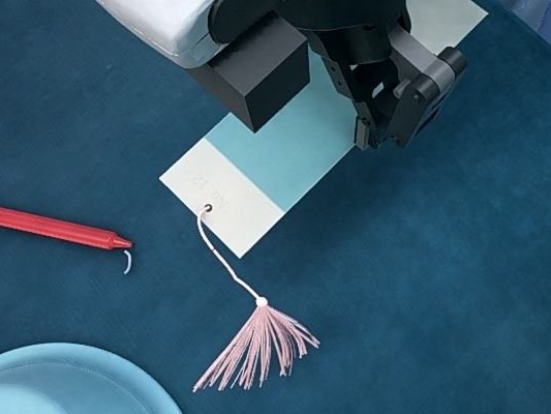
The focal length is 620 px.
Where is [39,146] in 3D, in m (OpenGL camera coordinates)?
(-0.209, 0.054, -0.553)

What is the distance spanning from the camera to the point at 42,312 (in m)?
0.51

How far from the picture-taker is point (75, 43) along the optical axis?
58.1cm

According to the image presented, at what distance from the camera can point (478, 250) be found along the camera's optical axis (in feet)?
1.59

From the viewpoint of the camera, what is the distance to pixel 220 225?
0.34 m

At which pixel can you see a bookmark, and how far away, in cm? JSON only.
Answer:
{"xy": [241, 187], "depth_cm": 34.2}

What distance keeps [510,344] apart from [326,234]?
0.539 ft

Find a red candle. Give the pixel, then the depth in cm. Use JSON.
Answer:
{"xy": [16, 222], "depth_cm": 51.9}

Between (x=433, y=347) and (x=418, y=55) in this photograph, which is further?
(x=433, y=347)

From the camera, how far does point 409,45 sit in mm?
243

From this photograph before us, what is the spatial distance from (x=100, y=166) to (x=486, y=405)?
0.37 meters

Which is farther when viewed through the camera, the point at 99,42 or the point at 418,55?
the point at 99,42

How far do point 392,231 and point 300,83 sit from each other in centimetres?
32.3

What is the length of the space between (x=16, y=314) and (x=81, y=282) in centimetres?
5.8

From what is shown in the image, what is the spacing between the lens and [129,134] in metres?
0.55

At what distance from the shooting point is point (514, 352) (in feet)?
1.51

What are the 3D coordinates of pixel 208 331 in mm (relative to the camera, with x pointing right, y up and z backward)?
(-53, -99, -490)

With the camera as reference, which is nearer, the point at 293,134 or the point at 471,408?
the point at 293,134

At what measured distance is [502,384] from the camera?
0.46m
